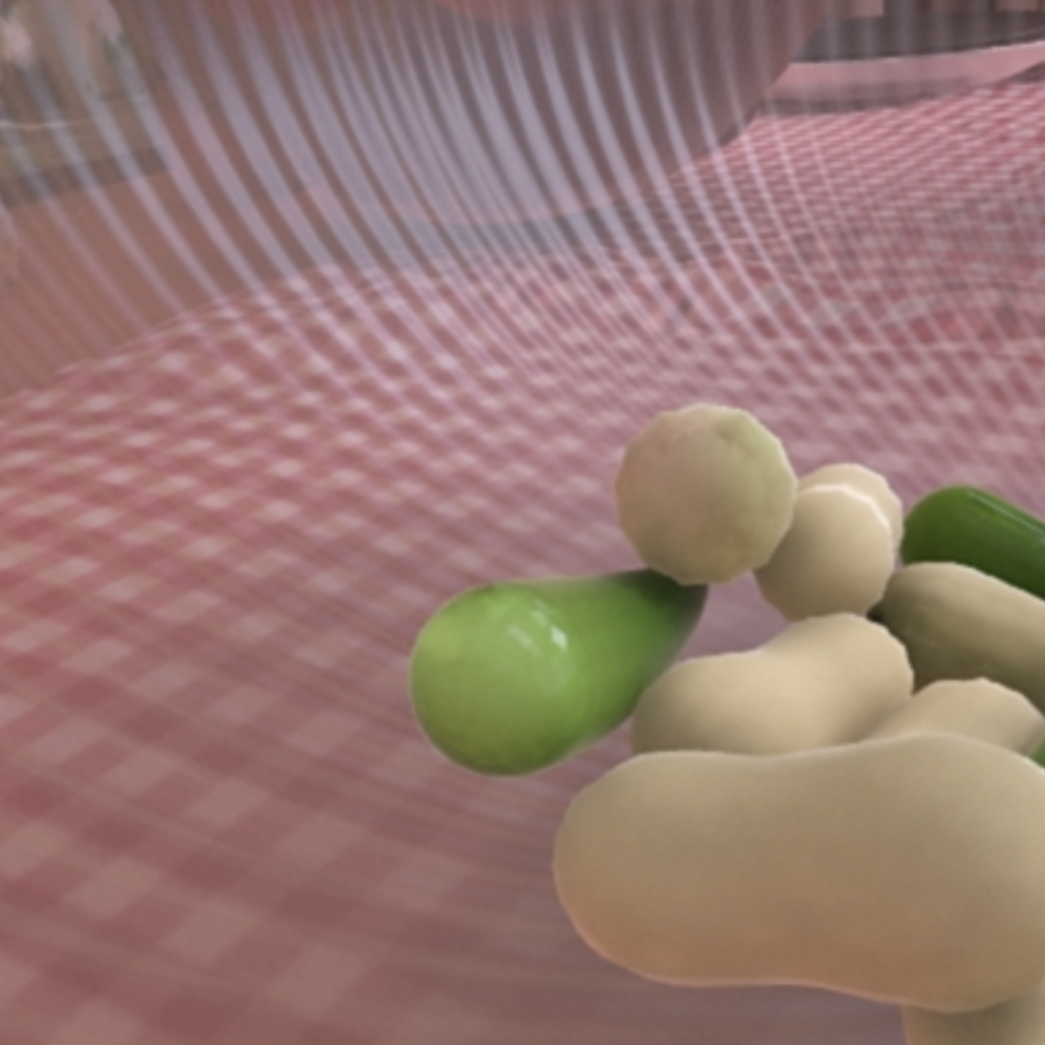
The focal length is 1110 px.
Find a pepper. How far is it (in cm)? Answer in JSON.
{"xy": [563, 687], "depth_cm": 8.2}
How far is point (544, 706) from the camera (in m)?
0.08
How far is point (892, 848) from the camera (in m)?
0.06
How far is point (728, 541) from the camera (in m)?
0.10
